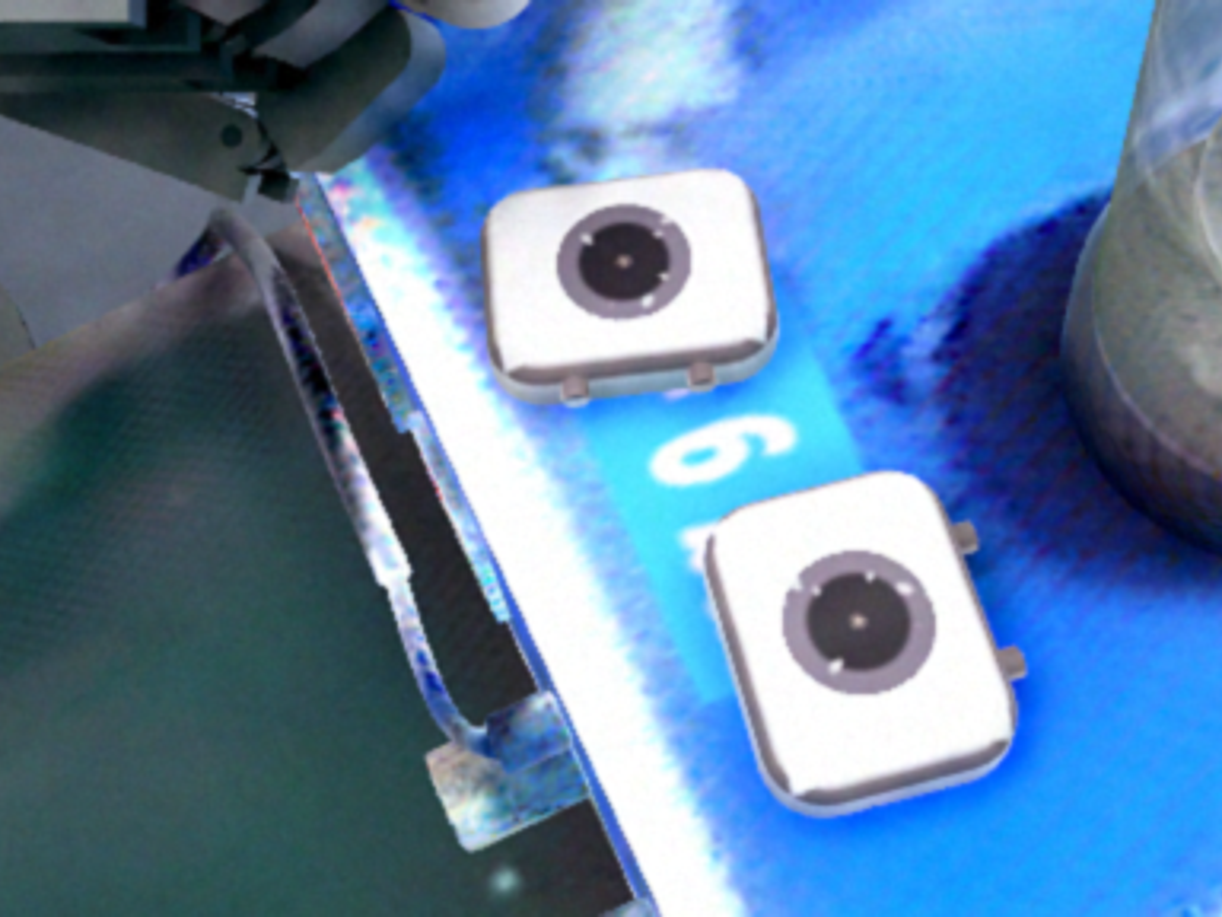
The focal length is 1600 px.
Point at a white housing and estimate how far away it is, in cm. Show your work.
Location: (828, 721)
Edge pixels: (823, 484), (915, 795)
Apparent size = √((915 − 823)² + (795 − 484)²) = 324 px
Real size ≈ 5.1 cm
Depth = focal length × real size / apparent size = 1600 × 5.1 / 324 = 25.2 cm
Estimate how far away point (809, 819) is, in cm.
25.0
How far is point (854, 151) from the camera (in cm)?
30.2
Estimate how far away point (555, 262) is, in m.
0.283
